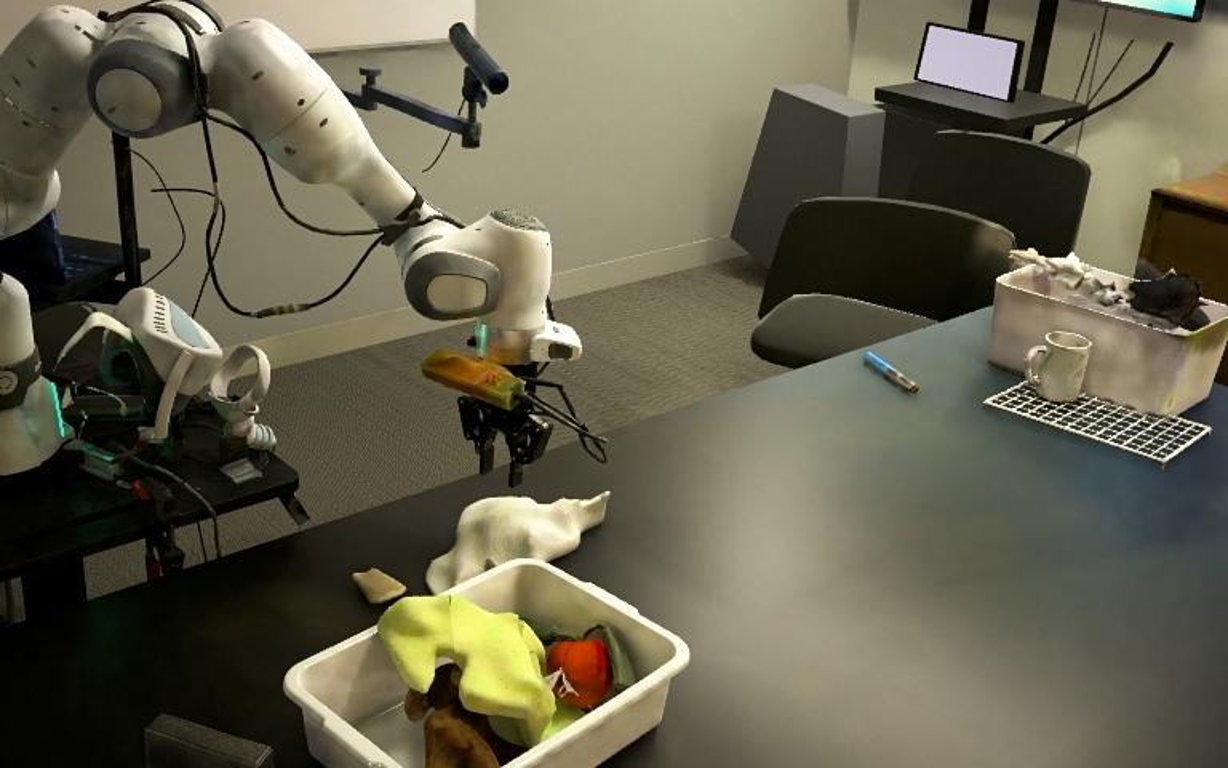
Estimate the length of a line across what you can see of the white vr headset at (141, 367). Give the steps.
Real span ≈ 14.9 cm
Edges: (109, 317), (172, 415)
Apparent span = √((172 - 109)² + (415 - 317)²) = 117 px
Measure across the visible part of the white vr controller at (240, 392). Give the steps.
Real span ≈ 12.2 cm
Edges: (236, 347), (244, 436)
Apparent span = √((244 - 236)² + (436 - 347)²) = 89 px
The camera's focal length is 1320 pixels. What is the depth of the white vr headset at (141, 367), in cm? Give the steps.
Distance from the camera = focal length × real span / apparent span = 1320 × 14.9 / 117 = 168.1 cm
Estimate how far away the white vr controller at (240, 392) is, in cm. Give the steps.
Distance from the camera = focal length × real span / apparent span = 1320 × 12.2 / 89 = 180.9 cm
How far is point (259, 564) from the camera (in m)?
1.694
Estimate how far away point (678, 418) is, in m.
2.170
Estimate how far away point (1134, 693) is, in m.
1.556
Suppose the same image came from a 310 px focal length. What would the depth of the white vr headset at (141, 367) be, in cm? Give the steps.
Distance from the camera = focal length × real span / apparent span = 310 × 14.9 / 117 = 39.5 cm
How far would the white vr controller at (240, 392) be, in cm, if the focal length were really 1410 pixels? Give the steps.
Distance from the camera = focal length × real span / apparent span = 1410 × 12.2 / 89 = 193.3 cm
